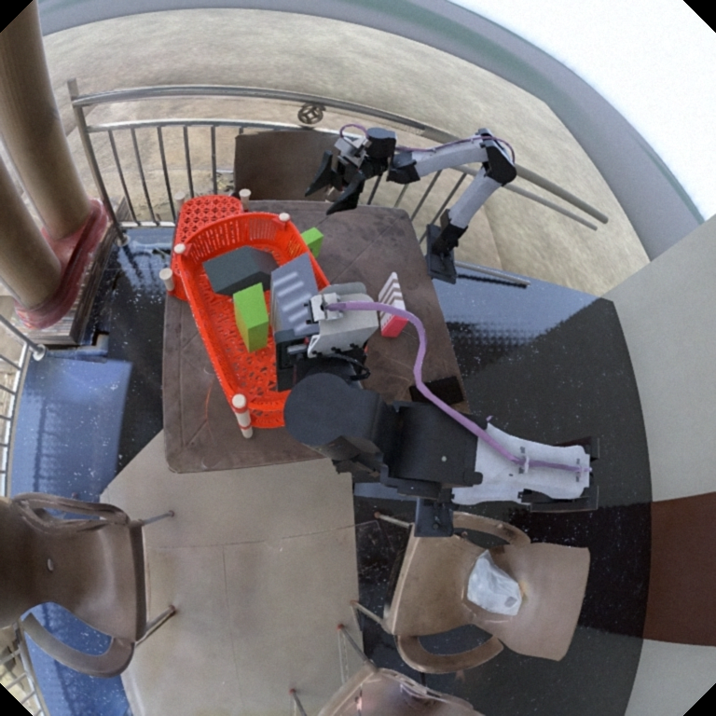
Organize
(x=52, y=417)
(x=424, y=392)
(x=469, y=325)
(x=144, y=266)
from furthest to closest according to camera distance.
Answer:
(x=469, y=325) > (x=144, y=266) > (x=52, y=417) > (x=424, y=392)

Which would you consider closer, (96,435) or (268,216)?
(268,216)

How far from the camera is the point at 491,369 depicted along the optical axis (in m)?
1.744

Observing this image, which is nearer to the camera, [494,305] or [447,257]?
[447,257]

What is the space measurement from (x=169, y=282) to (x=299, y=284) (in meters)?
0.445

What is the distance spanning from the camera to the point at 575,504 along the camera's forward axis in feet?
1.035

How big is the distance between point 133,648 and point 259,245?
1.146 metres

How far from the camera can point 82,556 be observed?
618 millimetres

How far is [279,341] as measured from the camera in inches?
12.56

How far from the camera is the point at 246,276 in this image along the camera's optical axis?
48.6 cm

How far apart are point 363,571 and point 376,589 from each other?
4.19 inches

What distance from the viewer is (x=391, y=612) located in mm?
850

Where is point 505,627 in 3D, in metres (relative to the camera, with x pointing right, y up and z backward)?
(0.511, -0.933, -0.804)

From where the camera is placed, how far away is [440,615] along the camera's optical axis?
855mm

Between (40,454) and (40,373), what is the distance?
0.376m

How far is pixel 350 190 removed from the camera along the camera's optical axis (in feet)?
2.235

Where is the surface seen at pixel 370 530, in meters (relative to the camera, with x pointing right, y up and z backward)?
(0.053, -0.725, -1.268)
